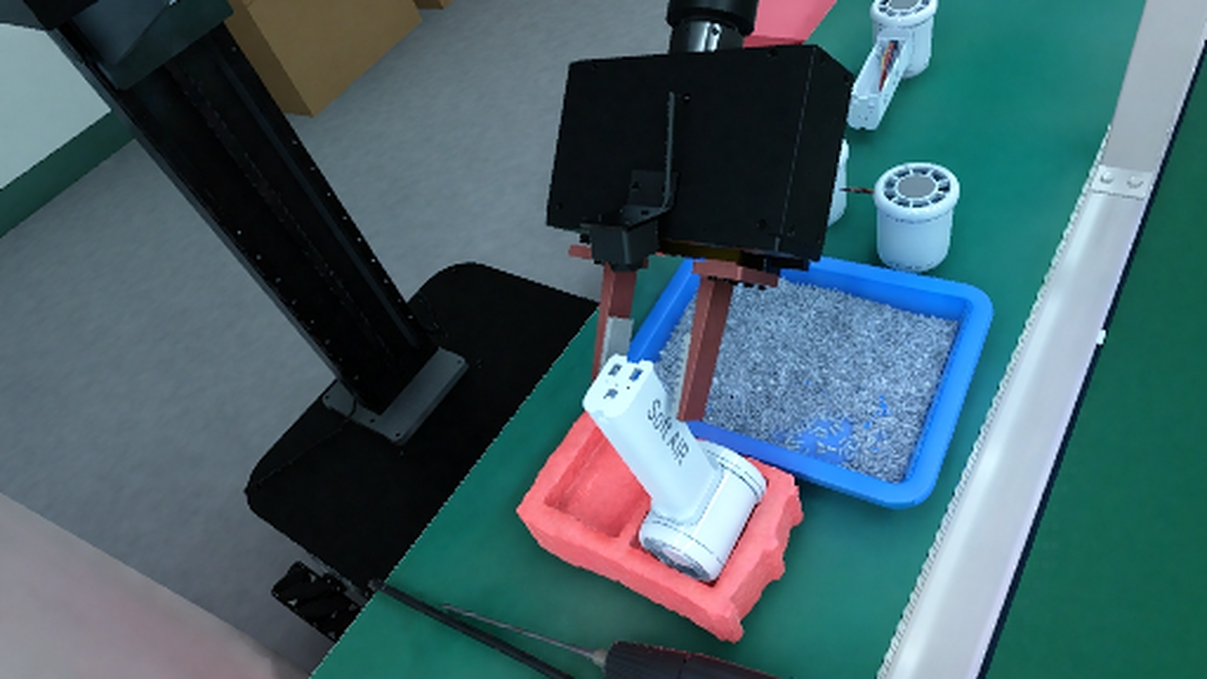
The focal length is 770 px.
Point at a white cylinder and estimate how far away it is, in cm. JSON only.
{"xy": [913, 201], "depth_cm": 53.3}
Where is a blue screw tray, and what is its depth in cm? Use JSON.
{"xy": [901, 284], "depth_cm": 53.2}
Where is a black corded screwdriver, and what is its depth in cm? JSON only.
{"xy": [675, 666], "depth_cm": 40.1}
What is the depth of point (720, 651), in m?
0.433
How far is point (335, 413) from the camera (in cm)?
123.5
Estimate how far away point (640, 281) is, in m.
0.639
